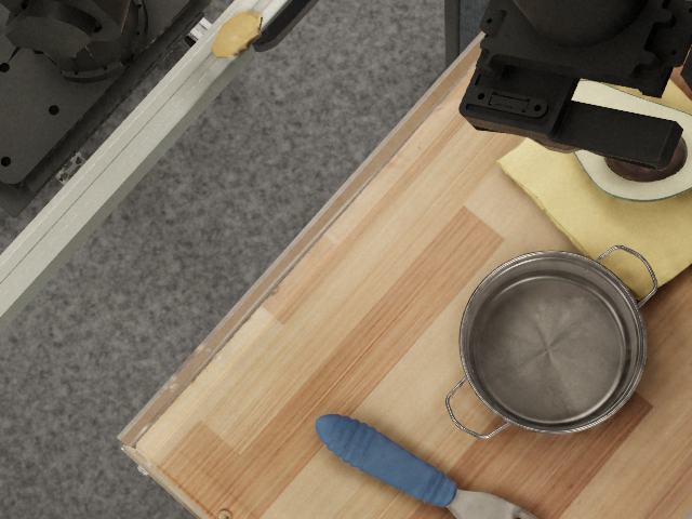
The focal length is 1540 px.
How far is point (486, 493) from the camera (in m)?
0.823
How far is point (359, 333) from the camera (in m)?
0.857
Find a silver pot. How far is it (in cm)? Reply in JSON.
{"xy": [556, 345], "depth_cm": 84.6}
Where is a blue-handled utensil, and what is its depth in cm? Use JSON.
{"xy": [404, 476], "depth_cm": 82.7}
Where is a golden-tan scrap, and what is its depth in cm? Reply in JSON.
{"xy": [233, 44], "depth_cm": 89.3}
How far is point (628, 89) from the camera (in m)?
0.870
